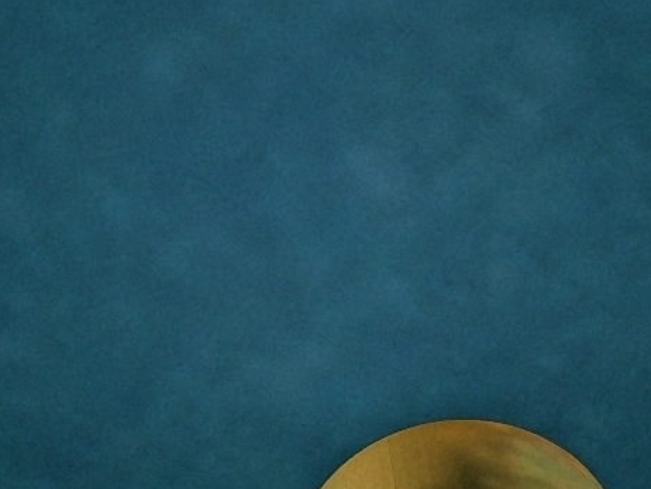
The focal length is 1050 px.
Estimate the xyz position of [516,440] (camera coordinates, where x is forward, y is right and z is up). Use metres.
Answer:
(0.282, 0.052, -0.053)

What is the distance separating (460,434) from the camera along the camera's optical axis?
0.282 m

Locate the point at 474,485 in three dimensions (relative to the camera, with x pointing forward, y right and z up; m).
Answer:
(0.252, 0.036, -0.059)

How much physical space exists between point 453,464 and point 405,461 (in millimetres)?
14

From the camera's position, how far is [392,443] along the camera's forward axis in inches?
11.30

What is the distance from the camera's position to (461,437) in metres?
0.280

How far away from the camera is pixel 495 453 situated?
0.888 ft

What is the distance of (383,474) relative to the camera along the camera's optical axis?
0.272m

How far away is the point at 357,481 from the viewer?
278 millimetres

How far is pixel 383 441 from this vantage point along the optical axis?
290mm

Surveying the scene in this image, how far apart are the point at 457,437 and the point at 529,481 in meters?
0.028

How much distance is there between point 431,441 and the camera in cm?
28.0

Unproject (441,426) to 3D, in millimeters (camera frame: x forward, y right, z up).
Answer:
(288, 32, -50)

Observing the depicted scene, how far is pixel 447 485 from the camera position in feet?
0.833
